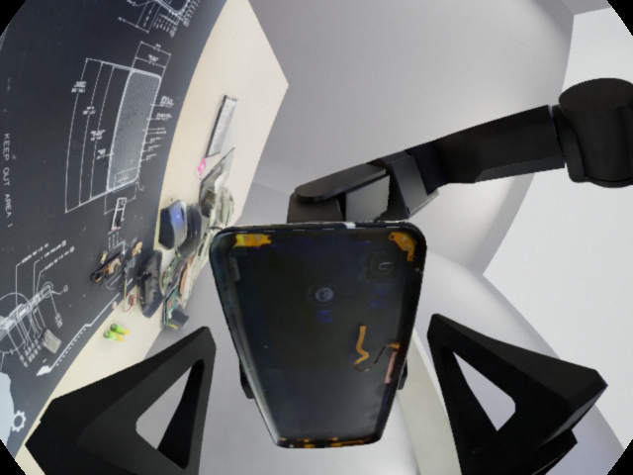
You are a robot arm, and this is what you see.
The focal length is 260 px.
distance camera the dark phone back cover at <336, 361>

11 cm

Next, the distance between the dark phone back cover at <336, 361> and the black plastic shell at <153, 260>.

28 cm

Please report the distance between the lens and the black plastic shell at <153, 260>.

28 cm

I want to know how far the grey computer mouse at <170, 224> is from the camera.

28 cm

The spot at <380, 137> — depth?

147 cm

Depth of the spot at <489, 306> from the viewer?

124 cm

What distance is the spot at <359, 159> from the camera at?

152 cm

